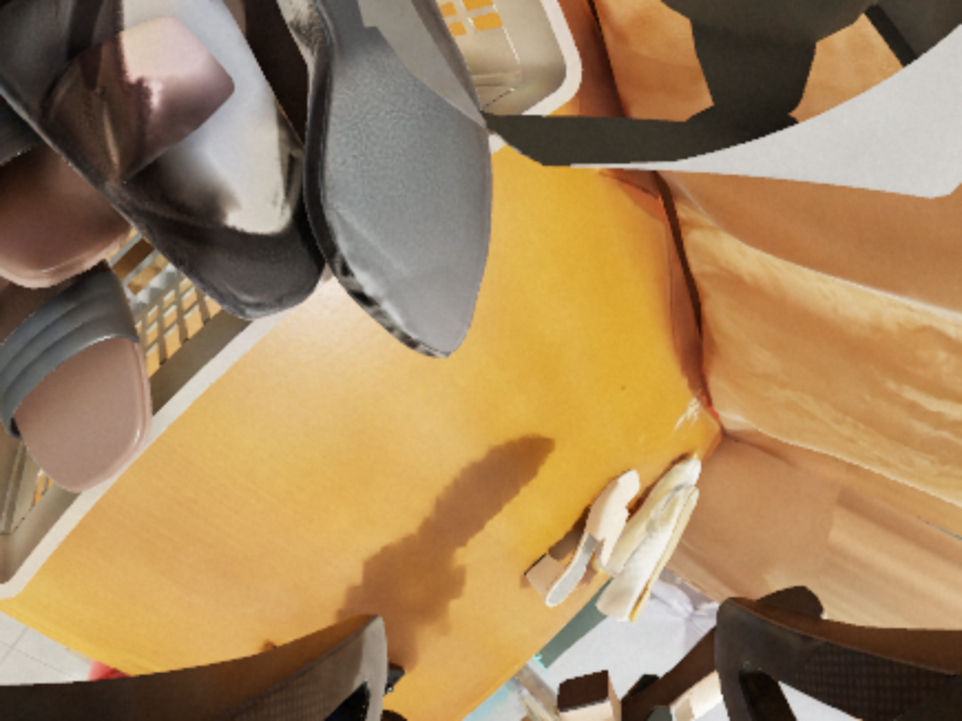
Query: Tell me whether the shoe at (189,184) is left or right of the end effector.
Result: left
Query: Does pixel (357,65) lie left or right of the jaws?
Result: left
Query: Is pixel (76,43) sitting left or right of the fingertips?
Result: left
Query: Would you say pixel (277,270) is less than 40 centimetres from the gripper's fingertips? (Y/N)
Result: Y.
Query: In the wrist-mounted camera's picture, how far above or below the tool's aim does the shoe at (189,184) appear? Use centimetres. Count up as positive.
Result: +11
Query: How much reach is still needed along the approach axis to get level with the shoe at (189,184)? Use centimetres.
Result: 8
Query: Should the arm shift up or down, in the image from its camera, to be aimed at pixel (357,65)?
Result: up
Query: How far past the fingertips, in the pointing direction, is pixel (357,65)? Use centimetres.
Result: 10
